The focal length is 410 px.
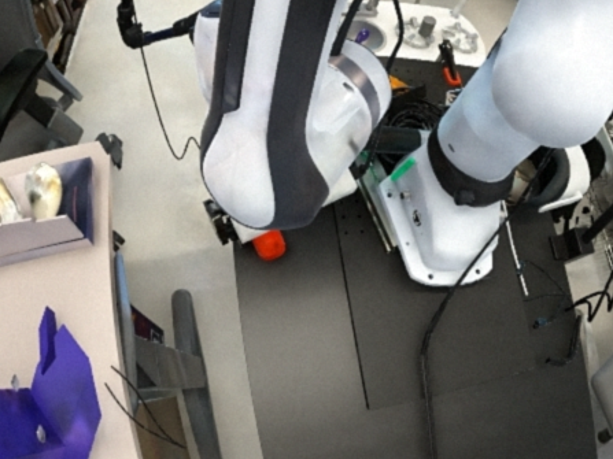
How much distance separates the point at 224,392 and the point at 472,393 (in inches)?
32.96

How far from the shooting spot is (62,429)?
362 mm

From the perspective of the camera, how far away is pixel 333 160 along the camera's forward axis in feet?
0.903

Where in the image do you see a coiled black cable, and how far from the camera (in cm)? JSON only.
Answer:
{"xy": [429, 119], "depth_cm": 68.5}

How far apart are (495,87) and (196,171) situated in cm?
126.9

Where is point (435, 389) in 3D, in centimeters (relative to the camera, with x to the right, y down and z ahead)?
(18.8, 23.8, 54.7)

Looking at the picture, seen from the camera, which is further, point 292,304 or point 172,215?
point 172,215

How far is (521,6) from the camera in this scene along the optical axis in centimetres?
25.2

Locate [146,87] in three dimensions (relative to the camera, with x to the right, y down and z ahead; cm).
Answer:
(-67.2, -58.8, 152.9)

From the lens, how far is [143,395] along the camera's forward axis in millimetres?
1137

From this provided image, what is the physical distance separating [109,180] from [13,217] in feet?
0.452

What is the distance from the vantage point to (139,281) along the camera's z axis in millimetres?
1262

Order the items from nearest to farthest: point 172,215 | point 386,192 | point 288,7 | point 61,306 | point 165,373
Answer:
point 288,7 → point 61,306 → point 386,192 → point 165,373 → point 172,215

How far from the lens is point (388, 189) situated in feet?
1.909

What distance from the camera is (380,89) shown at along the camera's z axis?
30.9cm

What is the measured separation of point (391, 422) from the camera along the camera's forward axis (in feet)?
1.758

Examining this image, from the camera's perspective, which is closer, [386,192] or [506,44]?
[506,44]

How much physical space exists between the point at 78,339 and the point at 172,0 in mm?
1850
